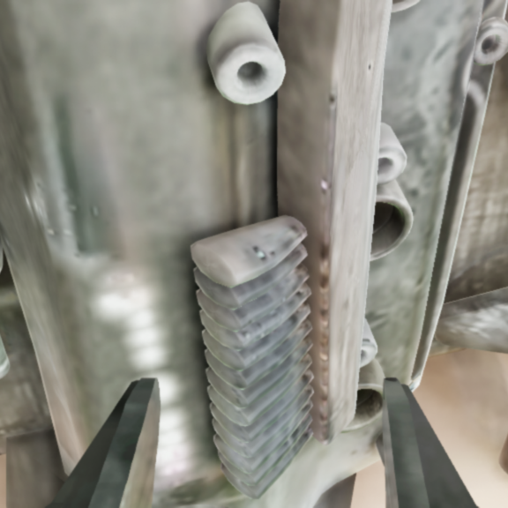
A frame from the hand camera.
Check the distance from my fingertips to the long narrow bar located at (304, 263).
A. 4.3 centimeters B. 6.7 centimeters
B. 6.7 centimeters
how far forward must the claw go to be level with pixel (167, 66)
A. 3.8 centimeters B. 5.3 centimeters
B. 5.3 centimeters
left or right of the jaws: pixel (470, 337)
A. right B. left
A. right
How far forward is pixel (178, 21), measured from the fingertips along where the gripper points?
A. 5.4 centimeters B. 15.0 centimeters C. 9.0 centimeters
A. 5.4 centimeters
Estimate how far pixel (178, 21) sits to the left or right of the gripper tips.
left 1.8 centimeters
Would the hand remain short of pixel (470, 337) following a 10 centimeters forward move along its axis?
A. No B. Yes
B. Yes
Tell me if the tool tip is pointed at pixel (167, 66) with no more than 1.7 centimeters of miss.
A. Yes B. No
B. No
